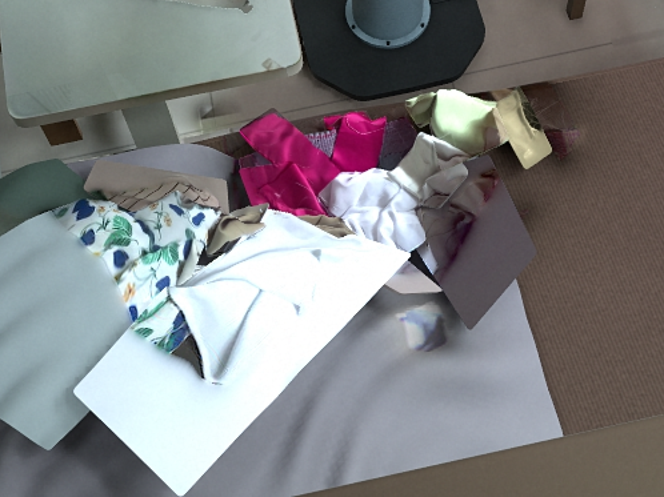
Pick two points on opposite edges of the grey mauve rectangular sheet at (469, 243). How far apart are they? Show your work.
Real size ≈ 20.9 cm
Endpoints: (429, 270), (518, 213)
Size in pixels = √((518 − 429)² + (270 − 213)²) = 106 px
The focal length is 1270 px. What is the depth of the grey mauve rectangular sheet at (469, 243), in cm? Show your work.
Distance from the camera = focal length × real size / size in pixels = 1270 × 20.9 / 106 = 250.4 cm
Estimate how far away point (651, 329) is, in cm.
247.5
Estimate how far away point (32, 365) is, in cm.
214.4
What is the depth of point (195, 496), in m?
2.195
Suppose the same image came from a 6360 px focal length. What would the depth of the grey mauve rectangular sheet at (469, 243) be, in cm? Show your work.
Distance from the camera = focal length × real size / size in pixels = 6360 × 20.9 / 106 = 1254.0 cm
